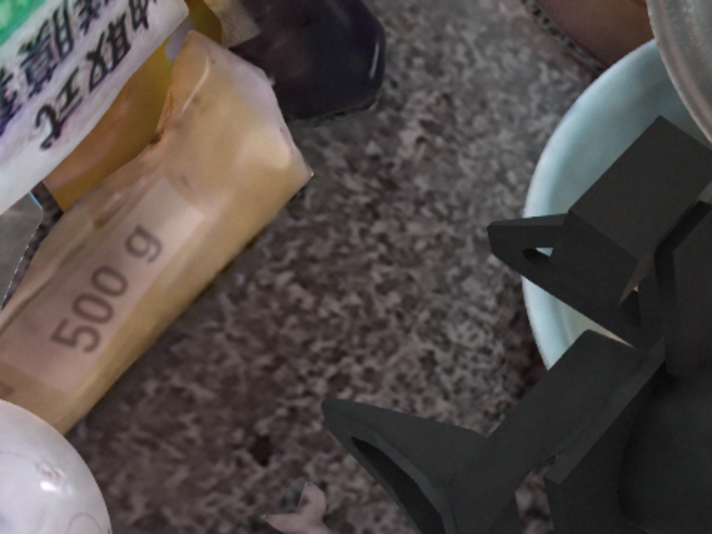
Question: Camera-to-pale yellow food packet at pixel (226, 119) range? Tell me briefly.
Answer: 789 millimetres, roughly.

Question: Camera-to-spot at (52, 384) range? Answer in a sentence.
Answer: The depth is 753 millimetres.

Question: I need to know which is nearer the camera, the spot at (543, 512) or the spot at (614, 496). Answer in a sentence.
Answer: The spot at (614, 496) is closest.

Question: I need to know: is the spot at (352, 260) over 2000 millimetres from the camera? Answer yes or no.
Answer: no

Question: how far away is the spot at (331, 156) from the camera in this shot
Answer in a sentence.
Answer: It's 838 millimetres away.

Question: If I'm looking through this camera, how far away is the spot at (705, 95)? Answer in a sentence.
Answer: That's 663 millimetres.

